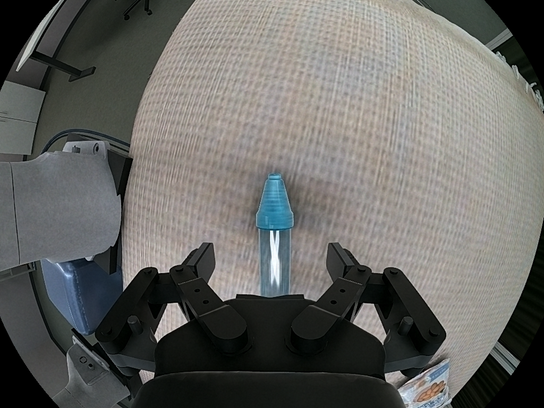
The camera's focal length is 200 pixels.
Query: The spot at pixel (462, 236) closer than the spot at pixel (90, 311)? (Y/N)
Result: Y
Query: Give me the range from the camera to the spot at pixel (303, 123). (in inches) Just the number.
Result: 7.1
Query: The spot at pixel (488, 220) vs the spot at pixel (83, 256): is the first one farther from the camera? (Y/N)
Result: N
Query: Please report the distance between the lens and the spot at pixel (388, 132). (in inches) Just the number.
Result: 6.7
